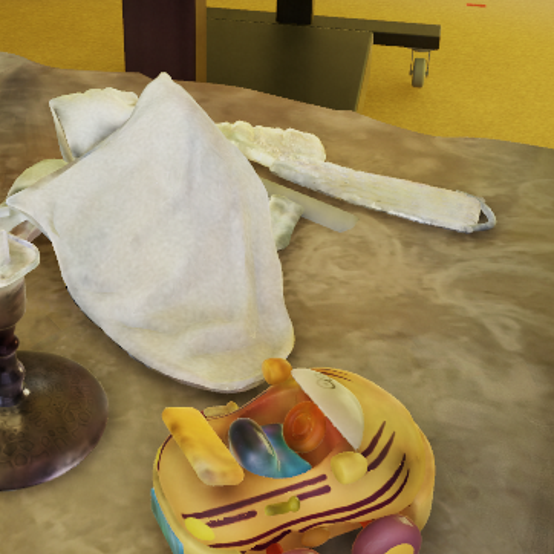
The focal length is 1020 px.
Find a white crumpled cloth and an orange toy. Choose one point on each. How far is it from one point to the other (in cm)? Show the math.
White crumpled cloth: pixel (133, 175), depth: about 57.6 cm
Orange toy: pixel (300, 456), depth: about 43.0 cm
Gap in the image plane: about 14.5 cm
Depth gap = 57.6 - 43.0 = 14.6 cm
Distance = sqrt(gap in the image plane^2 + depth gap^2) = sqrt(14.5^2 + 14.6^2) = 20.6 cm
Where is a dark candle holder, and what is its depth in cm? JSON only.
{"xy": [45, 401], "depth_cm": 48.7}
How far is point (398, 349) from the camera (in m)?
0.547
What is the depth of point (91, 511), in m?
0.450
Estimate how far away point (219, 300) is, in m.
0.549
